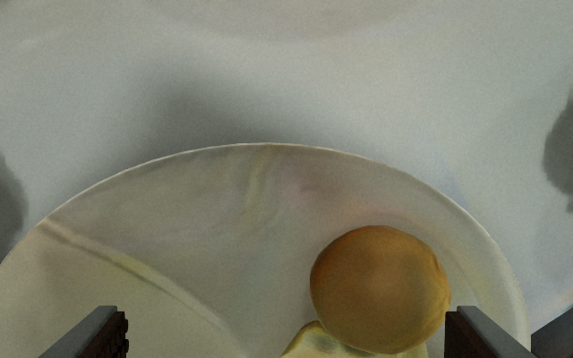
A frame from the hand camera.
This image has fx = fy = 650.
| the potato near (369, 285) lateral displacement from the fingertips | Right by 3.2 cm. |
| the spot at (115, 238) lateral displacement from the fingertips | Left by 7.0 cm. |
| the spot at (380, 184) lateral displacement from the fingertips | Right by 3.7 cm. |
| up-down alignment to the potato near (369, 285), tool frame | Down by 1.2 cm. |
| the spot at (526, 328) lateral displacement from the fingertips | Right by 10.7 cm. |
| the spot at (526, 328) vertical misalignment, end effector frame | Down by 4.2 cm. |
